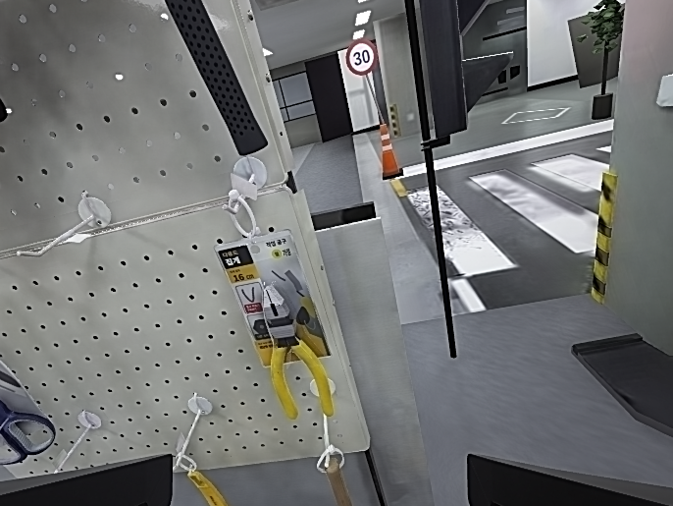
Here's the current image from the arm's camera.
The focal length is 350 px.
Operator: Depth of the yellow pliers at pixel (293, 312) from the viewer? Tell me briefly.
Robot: The depth is 31.4 cm.
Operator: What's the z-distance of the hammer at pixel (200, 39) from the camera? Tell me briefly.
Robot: 22.3 cm.
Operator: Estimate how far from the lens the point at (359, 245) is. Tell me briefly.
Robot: The camera is 40.2 cm from the point at (359, 245).
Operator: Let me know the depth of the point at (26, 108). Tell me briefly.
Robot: Its depth is about 31.5 cm.
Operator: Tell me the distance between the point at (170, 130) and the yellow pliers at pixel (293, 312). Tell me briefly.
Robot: ~20.5 cm
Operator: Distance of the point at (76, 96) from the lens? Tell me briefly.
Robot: About 31.1 cm.
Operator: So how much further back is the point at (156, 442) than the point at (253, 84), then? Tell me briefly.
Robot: Looks like 20.1 cm.
